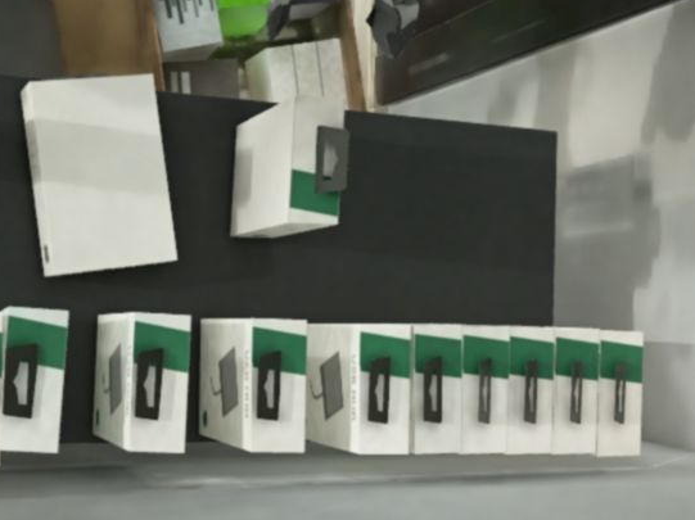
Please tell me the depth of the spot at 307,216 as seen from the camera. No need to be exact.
Approximately 0.92 m.
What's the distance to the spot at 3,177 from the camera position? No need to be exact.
Approximately 1.00 m.
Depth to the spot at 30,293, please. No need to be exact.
Approximately 1.00 m.
